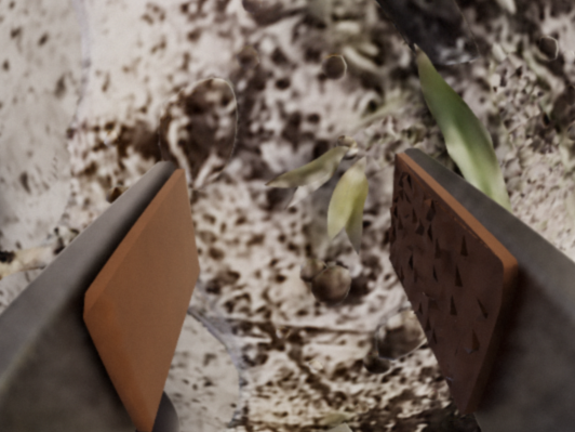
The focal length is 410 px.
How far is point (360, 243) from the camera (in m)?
0.136
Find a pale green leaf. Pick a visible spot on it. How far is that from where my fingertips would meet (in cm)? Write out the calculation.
Where the fingertips would meet: pixel (291, 214), depth ≈ 8.9 cm
Pale green leaf: pixel (352, 205), depth ≈ 13.1 cm
Ahead = object depth - fingertip depth = 13.1 - 8.9 = 4.2 cm
Right of the fingertips ≈ 2.1 cm
Down from the fingertips ≈ -0.1 cm
Distance = √(ahead² + right² + down²) = √(4.2² + 2.1² + (-0.1)²) = 4.7 cm
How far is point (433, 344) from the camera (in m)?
0.061
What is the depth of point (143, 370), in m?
0.050
